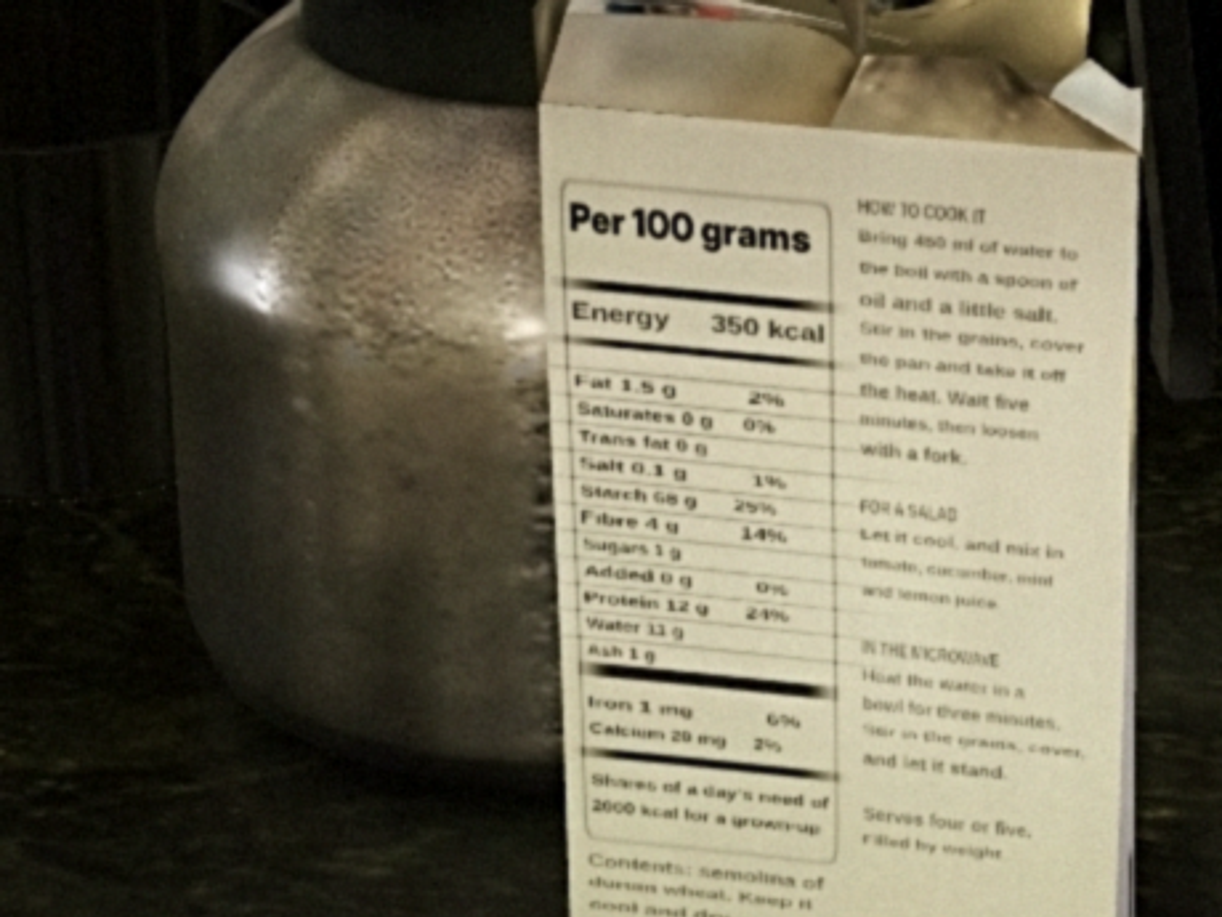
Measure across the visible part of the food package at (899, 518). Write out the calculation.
Physical size ≈ 9.7 cm
Opposite edges: (555, 518), (1134, 518)
Size in pixels = 1134 - 555 = 579 px
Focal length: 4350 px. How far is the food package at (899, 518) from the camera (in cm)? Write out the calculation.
Distance = focal length * physical size / size in pixels = 4350 * 9.7 / 579 = 72.9 cm
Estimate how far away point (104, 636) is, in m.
0.876
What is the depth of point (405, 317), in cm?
77.6
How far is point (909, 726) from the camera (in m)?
0.724
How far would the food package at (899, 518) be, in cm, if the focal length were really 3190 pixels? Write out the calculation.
Distance = focal length * physical size / size in pixels = 3190 * 9.7 / 579 = 53.4 cm
